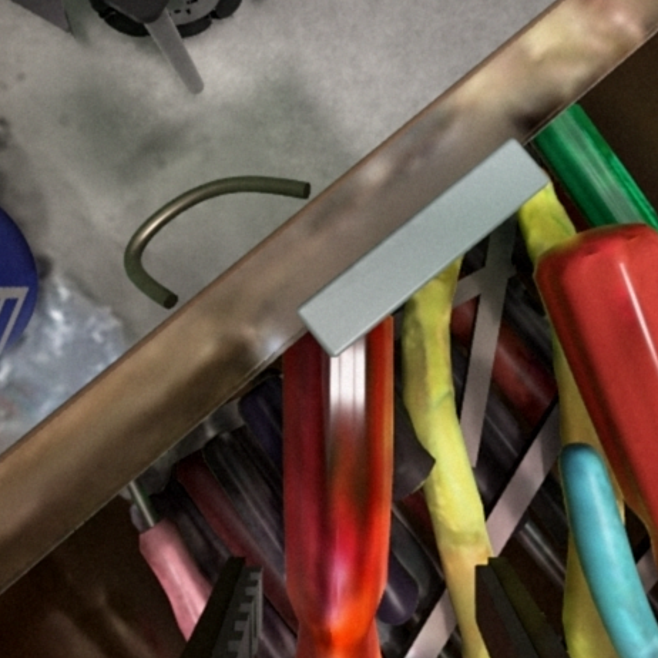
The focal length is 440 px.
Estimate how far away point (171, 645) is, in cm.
12.6
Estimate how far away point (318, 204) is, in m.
0.060
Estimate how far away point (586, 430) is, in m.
0.123
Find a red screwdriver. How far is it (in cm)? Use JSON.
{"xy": [338, 541], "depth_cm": 9.3}
